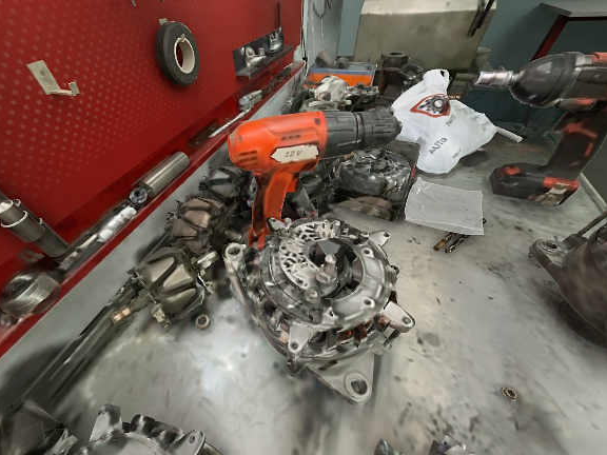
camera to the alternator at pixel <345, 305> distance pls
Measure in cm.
19.3cm
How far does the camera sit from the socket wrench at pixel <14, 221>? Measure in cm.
13.8cm
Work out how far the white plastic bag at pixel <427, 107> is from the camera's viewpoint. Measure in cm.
55.8cm
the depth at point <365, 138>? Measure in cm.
24.0cm
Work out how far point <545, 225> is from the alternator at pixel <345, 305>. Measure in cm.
44.7cm
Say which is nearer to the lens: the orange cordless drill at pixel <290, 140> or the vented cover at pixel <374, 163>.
the orange cordless drill
